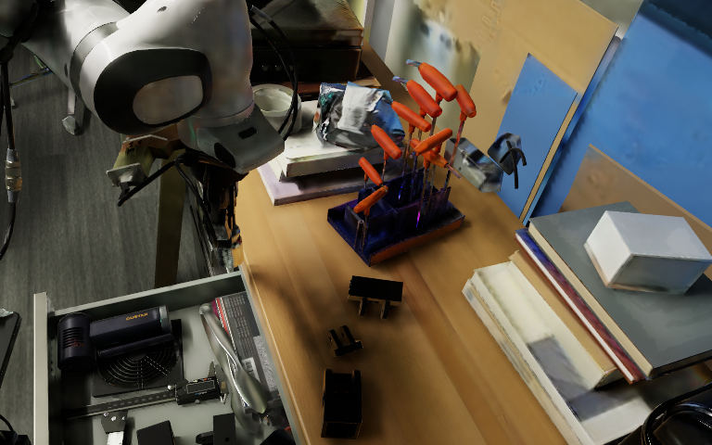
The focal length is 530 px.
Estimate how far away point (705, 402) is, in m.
0.498
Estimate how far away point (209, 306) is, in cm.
93.7
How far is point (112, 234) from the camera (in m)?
2.056
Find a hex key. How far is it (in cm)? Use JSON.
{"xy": [470, 111], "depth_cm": 78.2}
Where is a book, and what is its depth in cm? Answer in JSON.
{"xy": [631, 374], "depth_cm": 59.4}
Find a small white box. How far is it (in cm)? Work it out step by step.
Location: (613, 244)
Edges: (644, 291), (651, 214)
Size in the image = √((651 − 644)² + (291 − 214)²) = 77 px
Actual size ≈ 9.6 cm
Depth = focal length × actual size ÷ size in the image = 530 × 9.6 ÷ 77 = 66.1 cm
